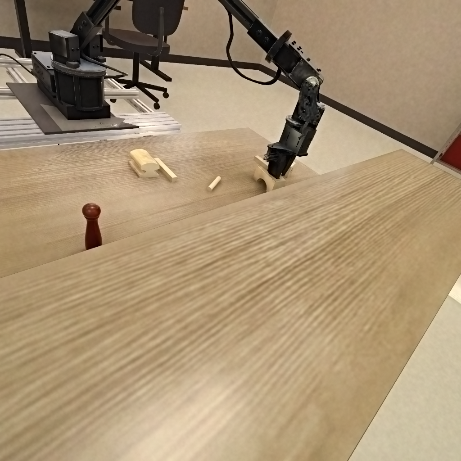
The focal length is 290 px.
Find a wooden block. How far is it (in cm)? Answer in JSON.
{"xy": [142, 168], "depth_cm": 49.4}
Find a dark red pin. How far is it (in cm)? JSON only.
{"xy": [92, 218], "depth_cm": 31.8}
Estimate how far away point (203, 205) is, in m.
0.49
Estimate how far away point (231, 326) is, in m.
0.17
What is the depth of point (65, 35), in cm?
49.9
